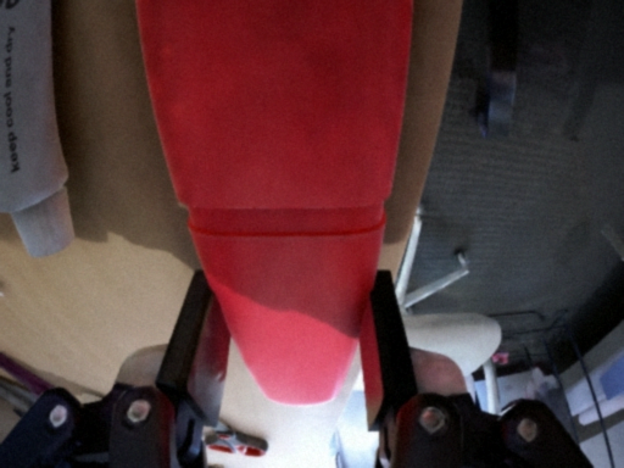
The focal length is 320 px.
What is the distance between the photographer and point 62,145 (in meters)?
0.07

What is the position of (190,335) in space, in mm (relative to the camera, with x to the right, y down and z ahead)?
(-26, 22, 64)

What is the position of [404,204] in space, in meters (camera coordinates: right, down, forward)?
(0.024, -0.008, 0.081)

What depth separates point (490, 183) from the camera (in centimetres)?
97.3

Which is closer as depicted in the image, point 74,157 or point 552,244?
point 74,157

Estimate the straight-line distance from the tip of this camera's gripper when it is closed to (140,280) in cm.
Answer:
5.9

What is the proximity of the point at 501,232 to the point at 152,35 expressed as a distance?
4.415 ft

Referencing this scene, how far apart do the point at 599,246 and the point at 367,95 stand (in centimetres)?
189.8

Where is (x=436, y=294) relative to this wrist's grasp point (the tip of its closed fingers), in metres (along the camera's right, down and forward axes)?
(0.590, 0.266, 1.306)

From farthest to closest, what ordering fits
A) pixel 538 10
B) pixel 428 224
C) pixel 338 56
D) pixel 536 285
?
pixel 536 285, pixel 428 224, pixel 538 10, pixel 338 56

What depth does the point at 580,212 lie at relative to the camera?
1048mm

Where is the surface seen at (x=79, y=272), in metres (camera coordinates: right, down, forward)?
(-0.092, 0.015, 0.102)

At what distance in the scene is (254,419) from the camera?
0.23 m

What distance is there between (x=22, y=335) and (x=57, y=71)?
218 millimetres

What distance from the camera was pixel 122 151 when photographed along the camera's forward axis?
69 millimetres

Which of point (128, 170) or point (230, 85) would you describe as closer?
point (230, 85)

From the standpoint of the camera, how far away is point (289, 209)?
0.06m

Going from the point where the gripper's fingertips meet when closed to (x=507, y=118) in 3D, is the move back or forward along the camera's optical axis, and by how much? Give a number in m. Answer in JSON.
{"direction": "forward", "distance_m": 0.639}

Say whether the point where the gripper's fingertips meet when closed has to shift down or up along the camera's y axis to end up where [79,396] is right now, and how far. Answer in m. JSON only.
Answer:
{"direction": "down", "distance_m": 0.165}

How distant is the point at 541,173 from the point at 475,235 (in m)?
0.36

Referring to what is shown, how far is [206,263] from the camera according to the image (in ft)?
0.22

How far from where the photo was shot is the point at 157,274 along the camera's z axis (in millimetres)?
101

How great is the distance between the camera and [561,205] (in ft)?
3.37

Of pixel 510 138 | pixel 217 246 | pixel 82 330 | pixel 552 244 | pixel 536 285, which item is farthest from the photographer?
pixel 536 285

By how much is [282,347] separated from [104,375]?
19.1cm

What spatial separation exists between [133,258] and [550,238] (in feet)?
5.07

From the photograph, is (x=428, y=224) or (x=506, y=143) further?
(x=428, y=224)
